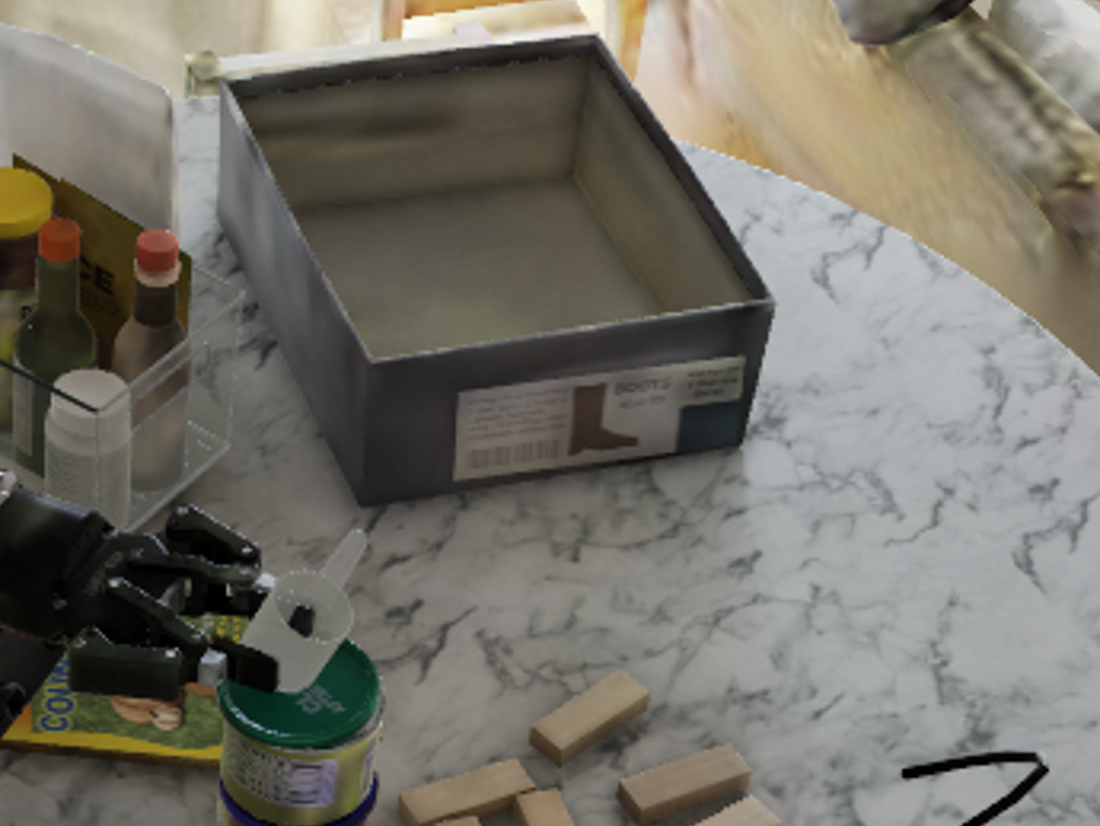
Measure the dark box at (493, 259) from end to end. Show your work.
Real size ≈ 30.8 cm
Opposite edges: (258, 299), (726, 221)
Size in the image = sqrt((726 - 258)^2 + (299 - 221)^2) = 474 px
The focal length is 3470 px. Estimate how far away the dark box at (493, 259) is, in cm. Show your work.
Distance from the camera = focal length * real size / size in the image = 3470 * 30.8 / 474 = 225.5 cm
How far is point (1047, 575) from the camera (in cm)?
218.1
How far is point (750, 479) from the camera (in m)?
2.220
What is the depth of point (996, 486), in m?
2.241
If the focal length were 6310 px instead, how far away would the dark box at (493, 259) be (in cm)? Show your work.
Distance from the camera = focal length * real size / size in the image = 6310 * 30.8 / 474 = 410.0 cm
